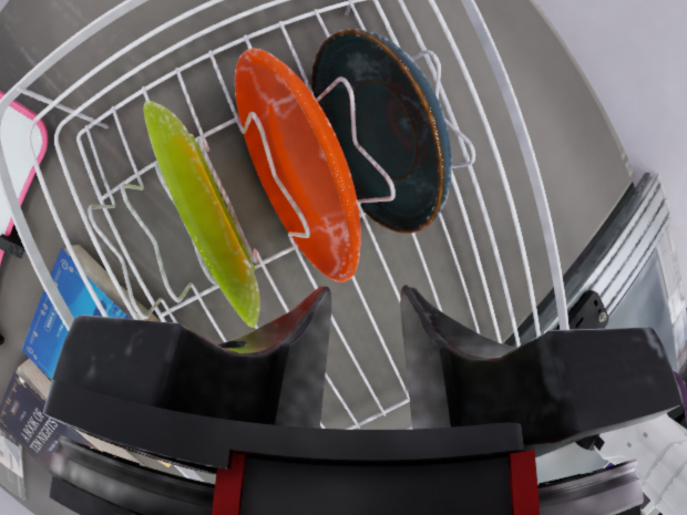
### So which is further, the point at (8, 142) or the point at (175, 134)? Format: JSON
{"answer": "point at (8, 142)"}

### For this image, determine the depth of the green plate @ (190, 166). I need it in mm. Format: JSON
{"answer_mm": 135}

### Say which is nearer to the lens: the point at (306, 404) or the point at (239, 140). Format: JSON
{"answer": "point at (306, 404)"}

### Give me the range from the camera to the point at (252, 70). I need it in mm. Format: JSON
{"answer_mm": 179}

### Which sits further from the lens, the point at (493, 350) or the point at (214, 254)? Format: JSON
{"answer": "point at (214, 254)"}

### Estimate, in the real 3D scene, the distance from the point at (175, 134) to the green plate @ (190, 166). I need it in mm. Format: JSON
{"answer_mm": 20}

